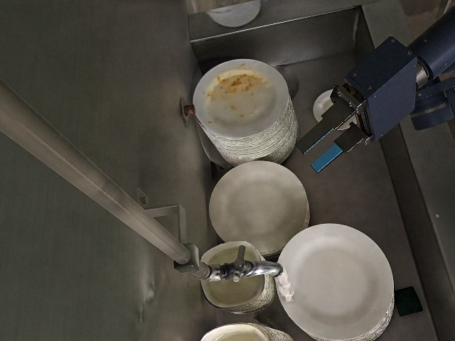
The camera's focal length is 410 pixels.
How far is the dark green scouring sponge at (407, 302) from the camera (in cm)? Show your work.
Real size ≈ 5.8 cm
Edges: (404, 288), (411, 313)
Size in the image = √((411 − 404)² + (313 − 288)²) = 26 px
Depth = focal length × real size ÷ size in the image = 410 × 5.8 ÷ 26 = 91.5 cm
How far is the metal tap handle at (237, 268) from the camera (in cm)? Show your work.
Real size ≈ 5.2 cm
Edges: (234, 281), (244, 245)
Size in the image = √((244 − 234)² + (281 − 245)²) = 37 px
Depth = focal length × real size ÷ size in the image = 410 × 5.2 ÷ 37 = 57.6 cm
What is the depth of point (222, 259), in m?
0.90
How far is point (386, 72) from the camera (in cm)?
48.1
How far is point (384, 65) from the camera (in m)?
0.48
